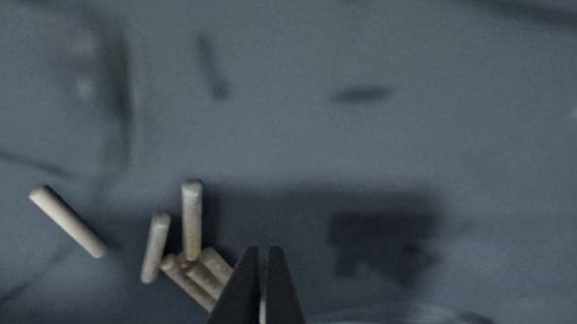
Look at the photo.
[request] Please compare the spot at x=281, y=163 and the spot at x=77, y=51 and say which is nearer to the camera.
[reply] The spot at x=77, y=51
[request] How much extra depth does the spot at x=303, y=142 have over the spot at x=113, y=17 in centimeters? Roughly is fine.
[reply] 2 cm
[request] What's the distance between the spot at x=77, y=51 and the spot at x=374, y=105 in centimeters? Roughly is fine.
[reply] 7 cm
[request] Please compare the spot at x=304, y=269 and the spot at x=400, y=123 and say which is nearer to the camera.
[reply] The spot at x=400, y=123
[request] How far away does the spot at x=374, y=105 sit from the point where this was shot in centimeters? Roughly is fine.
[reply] 10 cm
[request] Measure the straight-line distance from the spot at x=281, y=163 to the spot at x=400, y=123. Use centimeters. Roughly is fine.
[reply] 3 cm
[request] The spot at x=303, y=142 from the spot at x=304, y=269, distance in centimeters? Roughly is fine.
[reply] 5 cm
